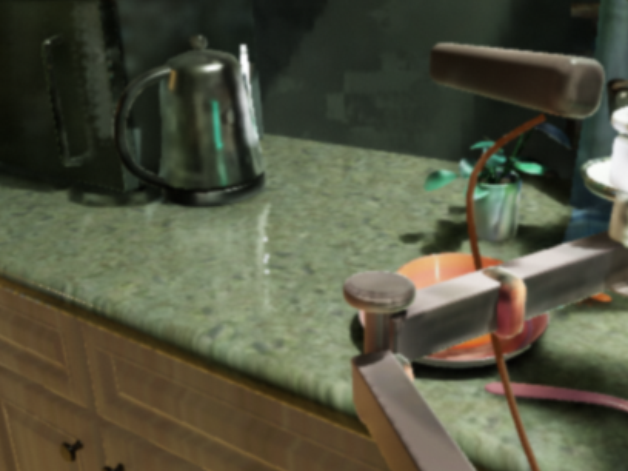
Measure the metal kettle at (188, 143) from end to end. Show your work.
Real size ≈ 22.7 cm
Endpoints: (179, 55), (195, 207)
Size in the image = √((195 − 179)² + (207 − 55)²) = 153 px
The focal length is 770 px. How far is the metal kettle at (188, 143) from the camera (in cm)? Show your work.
Depth = focal length × real size / size in the image = 770 × 22.7 / 153 = 114.2 cm
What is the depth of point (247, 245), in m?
1.024
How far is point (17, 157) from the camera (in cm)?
138.4
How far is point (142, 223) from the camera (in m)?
1.123
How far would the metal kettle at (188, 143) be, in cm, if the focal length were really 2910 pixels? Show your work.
Depth = focal length × real size / size in the image = 2910 × 22.7 / 153 = 431.7 cm
